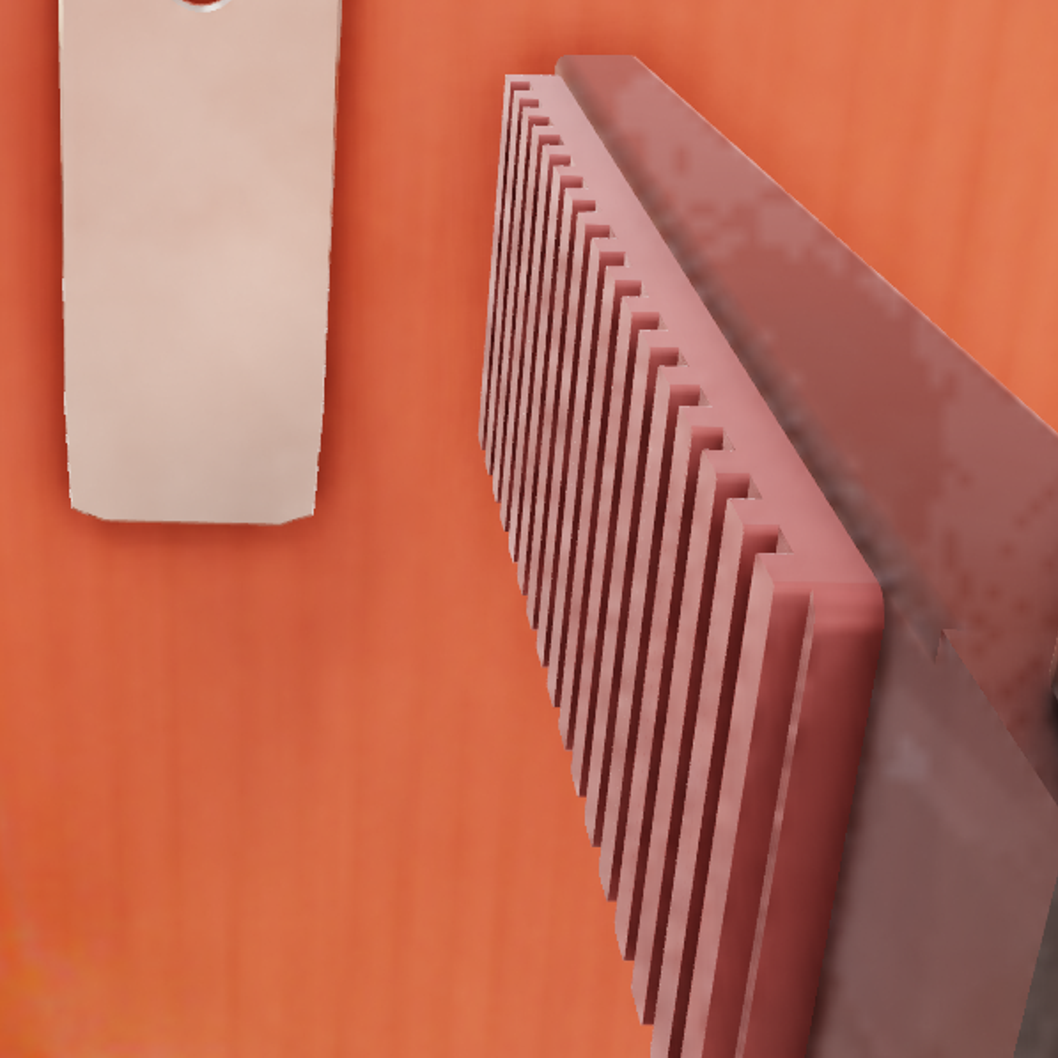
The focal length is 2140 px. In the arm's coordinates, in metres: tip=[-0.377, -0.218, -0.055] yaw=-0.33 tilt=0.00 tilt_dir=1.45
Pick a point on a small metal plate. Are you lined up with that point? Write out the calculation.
Small metal plate: pixel (188, 110)
Going straight down, the gripper lands at: (219, 171)
Offset right in the picture ≈ -0.002 m
Offset up in the picture ≈ 0.003 m
Picture right, in the arm's axes = (cos(yaw), sin(yaw)) = (cos(-0.33), sin(-0.33)) = (0.946, -0.324)
Picture up, in the arm's axes = (-sin(yaw), cos(yaw)) = (0.324, 0.946)
Move = offset right · picture right + offset up · picture up = -0.002 · (0.946, -0.324) + 0.003 · (0.324, 0.946) = (-0.001, 0.003) m
Goal = tip + move = (-0.377, -0.218) + (-0.001, 0.003) = (-0.378, -0.215) m
Length of the move = √((-0.001)² + 0.003²) = 0.003 m
Lined up (within 0.02 m)? 0.003 < 0.02, so yes
